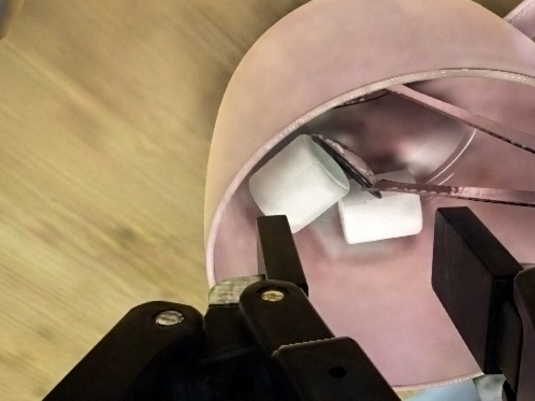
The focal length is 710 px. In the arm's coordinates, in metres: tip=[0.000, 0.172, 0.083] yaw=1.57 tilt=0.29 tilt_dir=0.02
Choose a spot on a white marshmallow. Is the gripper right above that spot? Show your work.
White marshmallow: at (301, 174)
Spot straight below the gripper: (302, 44)
Offset right in the image ≈ -0.003 m
Offset up in the image ≈ -0.040 m
Image right, in the arm's axes = (cos(yaw), sin(yaw)) = (cos(1.57), sin(1.57)) = (0.001, 1.000)
Image up, in the arm's axes = (-sin(yaw), cos(yaw)) = (-1.000, 0.001)
Move = offset right × image right + offset up × image up = -0.003 × (0.001, 1.000) + (-0.040) × (-1.000, 0.001) = (0.040, -0.003) m
New position = tip + move = (0.000, 0.172) + (0.040, -0.003) = (0.040, 0.169) m
Length of the move = √(0.040² + (-0.003)²) = 0.040 m
Lined up (within 0.02 m)? 0.040 ≥ 0.02, so no
